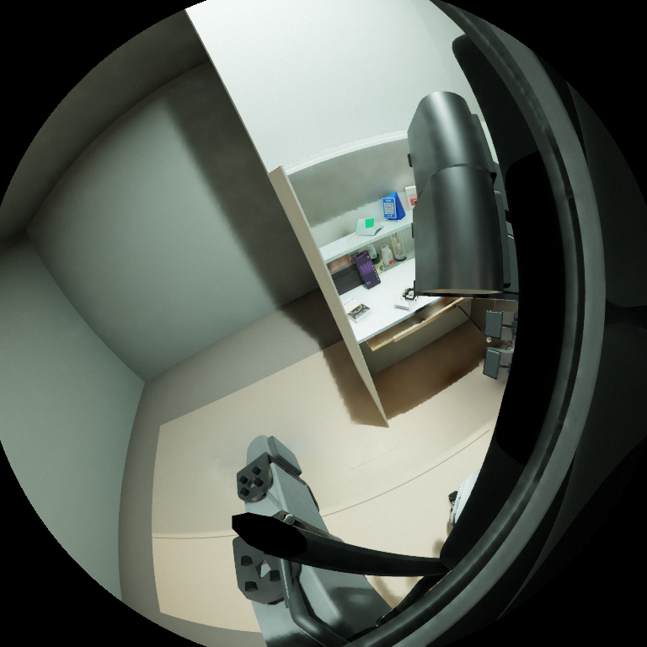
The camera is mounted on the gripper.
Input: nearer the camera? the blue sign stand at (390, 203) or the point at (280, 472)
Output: The point at (280, 472)
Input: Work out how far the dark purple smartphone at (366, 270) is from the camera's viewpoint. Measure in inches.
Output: Roughly 38.6 in
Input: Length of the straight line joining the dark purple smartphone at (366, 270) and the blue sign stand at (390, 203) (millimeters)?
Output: Roughly 330 mm
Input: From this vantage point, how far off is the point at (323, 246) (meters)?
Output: Roughly 1.032 m
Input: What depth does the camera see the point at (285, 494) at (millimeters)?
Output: Roughly 76 mm
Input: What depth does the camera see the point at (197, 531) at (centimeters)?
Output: Roughly 107.3 cm
